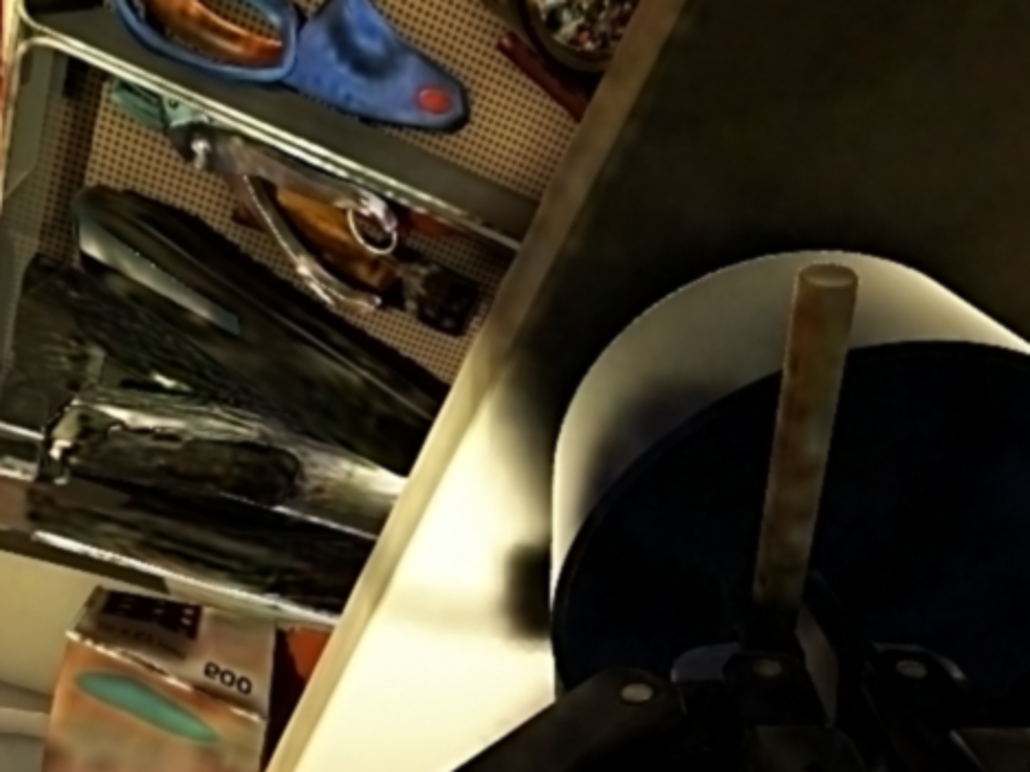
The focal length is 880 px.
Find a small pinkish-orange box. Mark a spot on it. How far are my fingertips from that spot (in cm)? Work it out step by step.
Where the fingertips would meet: at (764, 619), depth: about 16.6 cm
Small pinkish-orange box: at (141, 693), depth: about 39.4 cm
Forward = object depth - fingertip depth = 39.4 - 16.6 = 22.8 cm
Right of the fingertips: about -23.3 cm
Down from the fingertips: about 8.1 cm
Distance = sqrt(forward^2 + right^2 + down^2) = sqrt(22.8^2 + (-23.3)^2 + 8.1^2) = 33.6 cm
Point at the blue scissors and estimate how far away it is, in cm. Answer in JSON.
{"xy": [324, 51], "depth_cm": 30.1}
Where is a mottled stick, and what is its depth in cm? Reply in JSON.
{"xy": [804, 418], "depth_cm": 12.3}
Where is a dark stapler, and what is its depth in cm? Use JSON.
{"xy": [331, 386], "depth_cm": 35.0}
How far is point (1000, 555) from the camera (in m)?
0.193
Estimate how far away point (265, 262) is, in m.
0.365
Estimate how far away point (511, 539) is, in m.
0.206
